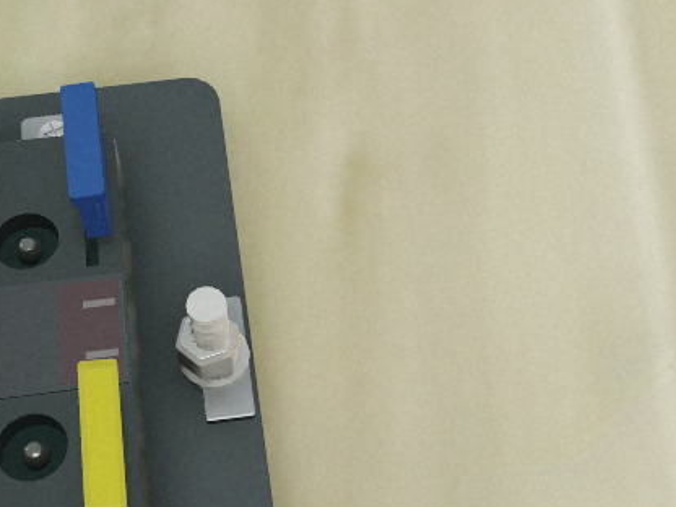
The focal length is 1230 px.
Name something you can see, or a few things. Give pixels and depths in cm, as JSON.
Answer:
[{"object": "blue fuse", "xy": [83, 148], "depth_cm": 15.3}, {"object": "yellow fuse", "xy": [101, 398], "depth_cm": 13.6}]

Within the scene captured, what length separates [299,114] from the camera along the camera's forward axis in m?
0.20

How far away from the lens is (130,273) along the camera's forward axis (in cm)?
16.9

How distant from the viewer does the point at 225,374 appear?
0.16 m

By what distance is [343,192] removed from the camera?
18.8cm

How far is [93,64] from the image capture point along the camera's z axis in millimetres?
200

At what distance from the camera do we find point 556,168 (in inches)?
7.53

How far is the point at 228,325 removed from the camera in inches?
6.20

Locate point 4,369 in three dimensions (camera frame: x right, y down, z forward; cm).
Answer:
(-4.1, 1.4, 15.0)

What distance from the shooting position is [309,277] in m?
0.18
